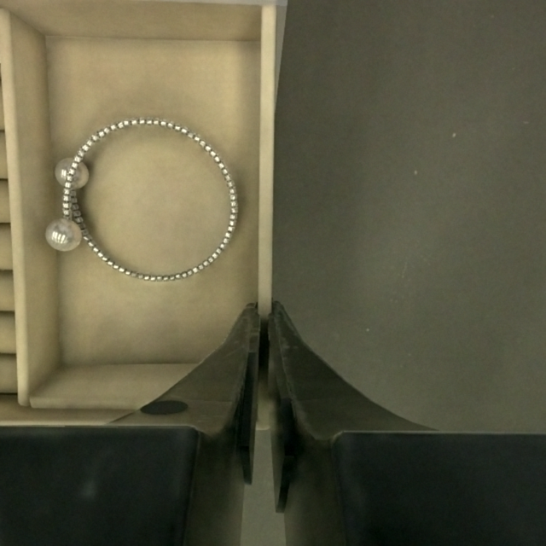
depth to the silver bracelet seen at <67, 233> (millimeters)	134
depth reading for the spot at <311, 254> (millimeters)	224
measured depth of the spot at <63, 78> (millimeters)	141
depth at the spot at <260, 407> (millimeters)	134
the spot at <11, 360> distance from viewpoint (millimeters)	145
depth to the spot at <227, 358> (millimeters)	94
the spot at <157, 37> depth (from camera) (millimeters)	137
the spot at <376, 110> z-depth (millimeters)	218
